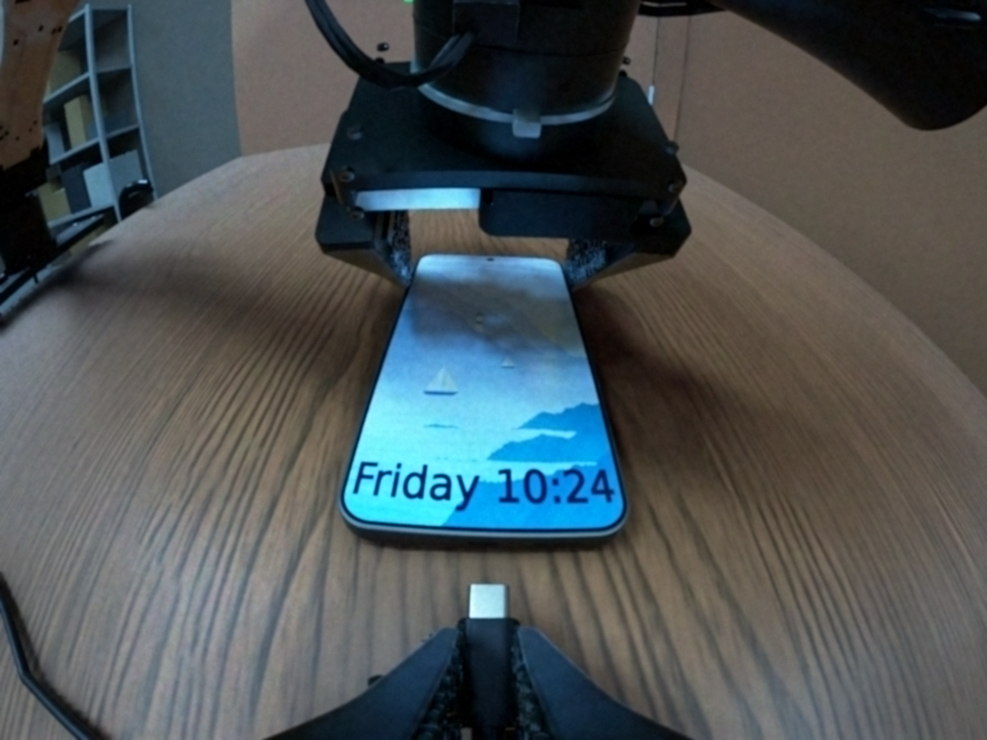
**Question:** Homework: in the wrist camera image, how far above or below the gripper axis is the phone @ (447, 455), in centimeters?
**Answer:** Up 2.5 cm.

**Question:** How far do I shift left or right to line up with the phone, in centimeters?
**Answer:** Left 1.2 cm.

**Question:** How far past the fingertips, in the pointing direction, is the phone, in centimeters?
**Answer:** 5.1 cm.

